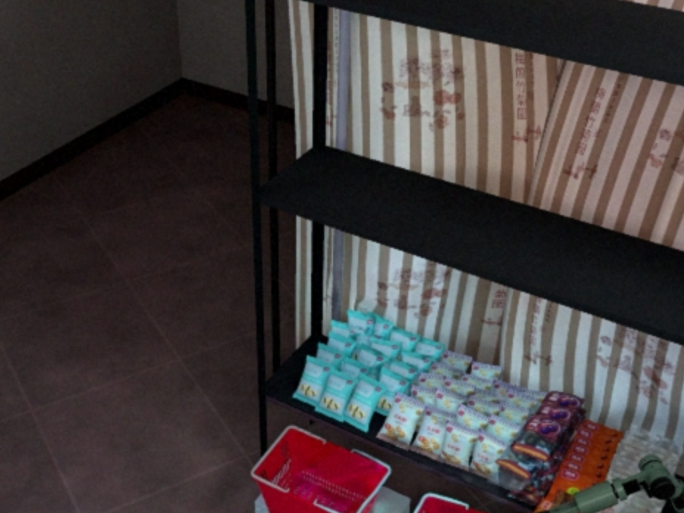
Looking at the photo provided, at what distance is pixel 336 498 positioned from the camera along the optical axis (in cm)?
304.2

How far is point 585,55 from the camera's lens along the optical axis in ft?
6.244

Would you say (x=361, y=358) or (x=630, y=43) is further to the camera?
(x=361, y=358)

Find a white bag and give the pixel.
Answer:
[465,437]

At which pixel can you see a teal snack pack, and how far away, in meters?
[361, 341], 3.065 meters

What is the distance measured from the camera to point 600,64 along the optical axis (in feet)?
6.223

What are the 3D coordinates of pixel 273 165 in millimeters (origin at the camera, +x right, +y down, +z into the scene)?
(-232, -306, 3153)

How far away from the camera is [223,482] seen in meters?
3.231

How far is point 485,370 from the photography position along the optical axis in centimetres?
297.0

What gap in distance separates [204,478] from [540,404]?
3.908 feet

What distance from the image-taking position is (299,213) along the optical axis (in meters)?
2.519

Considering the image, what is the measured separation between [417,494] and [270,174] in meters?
1.208

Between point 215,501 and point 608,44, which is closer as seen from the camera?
point 608,44

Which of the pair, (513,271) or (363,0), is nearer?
(363,0)

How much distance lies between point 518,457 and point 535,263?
0.645m

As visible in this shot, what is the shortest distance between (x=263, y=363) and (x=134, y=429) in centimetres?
79.2

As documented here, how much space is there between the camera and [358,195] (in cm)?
257.8

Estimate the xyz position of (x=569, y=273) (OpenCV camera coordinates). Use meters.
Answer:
(0.558, 0.042, 2.300)

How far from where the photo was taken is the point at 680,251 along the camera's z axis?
7.849ft
